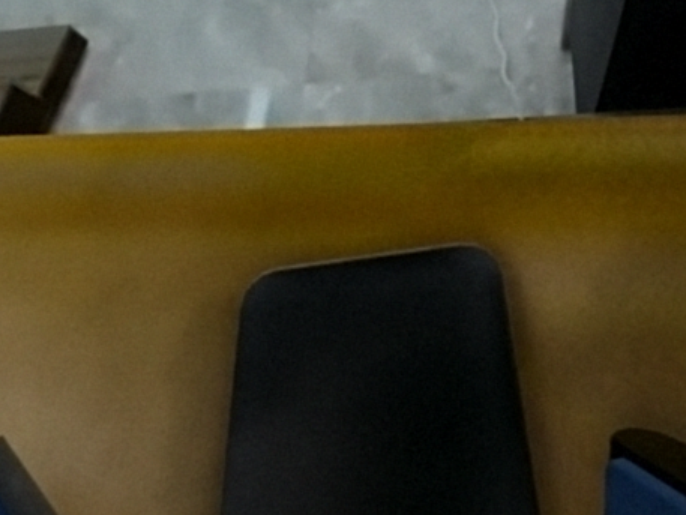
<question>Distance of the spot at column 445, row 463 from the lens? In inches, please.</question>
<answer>About 4.2 in.</answer>
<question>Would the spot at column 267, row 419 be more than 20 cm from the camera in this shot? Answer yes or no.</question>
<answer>No.</answer>
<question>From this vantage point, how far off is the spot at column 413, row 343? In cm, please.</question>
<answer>About 11.8 cm.</answer>
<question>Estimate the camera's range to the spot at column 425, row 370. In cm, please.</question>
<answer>About 11.5 cm.</answer>
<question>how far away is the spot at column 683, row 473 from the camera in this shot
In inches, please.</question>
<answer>About 2.7 in.</answer>
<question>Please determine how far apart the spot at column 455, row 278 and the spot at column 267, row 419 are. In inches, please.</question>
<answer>About 2.3 in.</answer>
